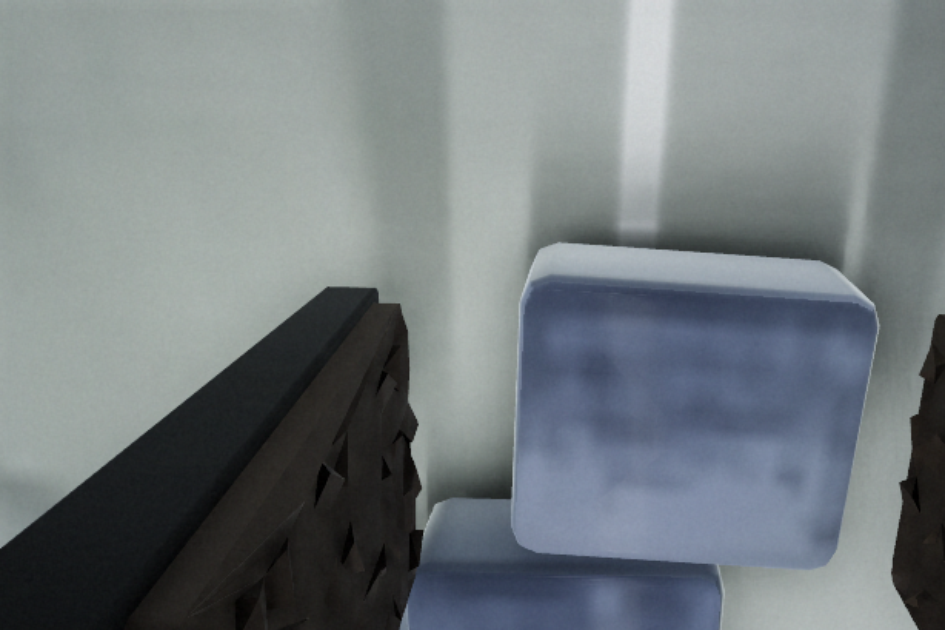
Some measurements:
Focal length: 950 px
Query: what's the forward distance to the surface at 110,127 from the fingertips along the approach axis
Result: approximately 2.5 cm
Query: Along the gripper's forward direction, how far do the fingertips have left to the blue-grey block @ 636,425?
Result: approximately 0.7 cm
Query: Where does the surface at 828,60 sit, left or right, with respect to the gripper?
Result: right
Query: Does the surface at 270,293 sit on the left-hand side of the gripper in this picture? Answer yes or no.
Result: yes
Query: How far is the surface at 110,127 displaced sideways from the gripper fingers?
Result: left: 5.3 cm
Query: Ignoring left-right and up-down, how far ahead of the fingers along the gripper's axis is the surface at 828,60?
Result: approximately 2.4 cm
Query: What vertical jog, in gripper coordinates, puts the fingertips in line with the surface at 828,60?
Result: up: 2.9 cm
